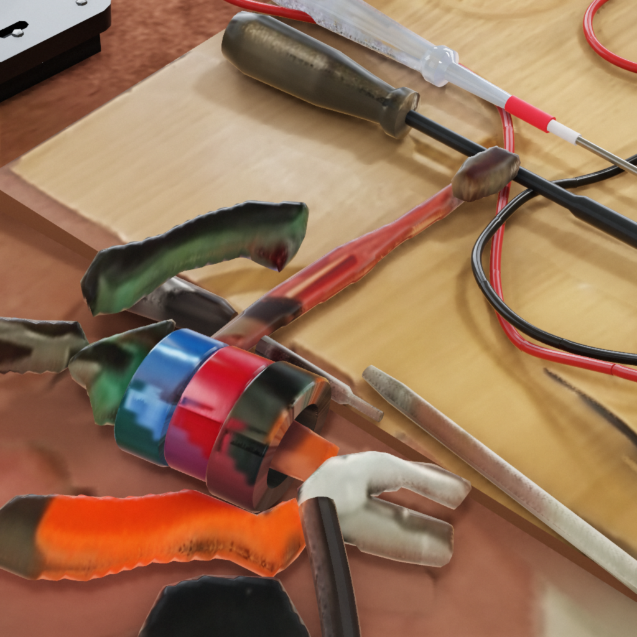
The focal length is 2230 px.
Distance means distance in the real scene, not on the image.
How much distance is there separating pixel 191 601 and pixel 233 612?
1.4cm

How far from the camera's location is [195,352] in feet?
2.392

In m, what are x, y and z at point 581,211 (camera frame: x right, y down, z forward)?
(0.097, -0.039, 0.822)

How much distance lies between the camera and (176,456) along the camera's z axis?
718 millimetres

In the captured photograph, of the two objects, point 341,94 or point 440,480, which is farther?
point 341,94

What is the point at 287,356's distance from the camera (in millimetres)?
763

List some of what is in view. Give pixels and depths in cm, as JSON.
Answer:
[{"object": "long thin grey rod", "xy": [468, 449], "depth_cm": 73.8}]

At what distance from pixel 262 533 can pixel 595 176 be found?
0.235m

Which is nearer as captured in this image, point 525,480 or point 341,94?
point 525,480

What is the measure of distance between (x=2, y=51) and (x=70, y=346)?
188 mm

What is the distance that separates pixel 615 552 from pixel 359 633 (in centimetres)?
9.3

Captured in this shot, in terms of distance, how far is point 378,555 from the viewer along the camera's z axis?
27.43 inches

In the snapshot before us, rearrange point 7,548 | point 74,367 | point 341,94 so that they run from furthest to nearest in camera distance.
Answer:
1. point 341,94
2. point 74,367
3. point 7,548

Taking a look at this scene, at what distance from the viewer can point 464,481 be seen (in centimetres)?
71.3

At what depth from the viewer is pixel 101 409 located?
735mm

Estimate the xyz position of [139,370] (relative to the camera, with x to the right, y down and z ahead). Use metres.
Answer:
(-0.058, 0.017, 0.724)

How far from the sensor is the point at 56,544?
2.251 feet

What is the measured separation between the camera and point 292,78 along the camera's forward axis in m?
0.872
